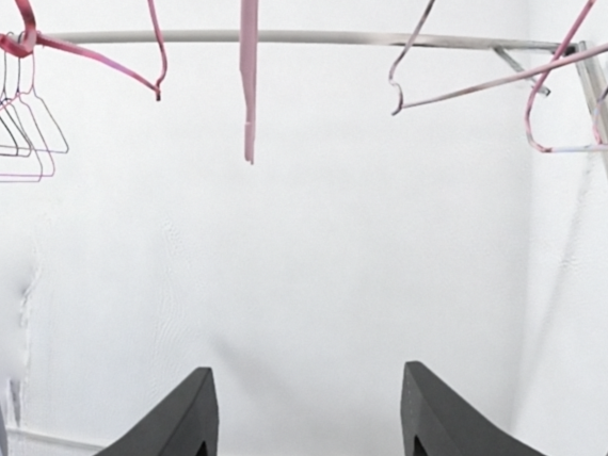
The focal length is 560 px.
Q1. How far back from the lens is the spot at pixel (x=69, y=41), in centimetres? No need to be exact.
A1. 82cm.

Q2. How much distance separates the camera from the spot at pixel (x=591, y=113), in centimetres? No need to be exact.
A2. 78cm.

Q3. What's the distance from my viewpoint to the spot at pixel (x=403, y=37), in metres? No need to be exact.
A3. 0.81m.

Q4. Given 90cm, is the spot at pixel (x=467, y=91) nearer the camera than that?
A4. Yep.

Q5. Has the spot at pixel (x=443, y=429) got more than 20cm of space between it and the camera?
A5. Nope.

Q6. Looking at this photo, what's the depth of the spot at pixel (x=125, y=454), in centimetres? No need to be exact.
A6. 7cm.

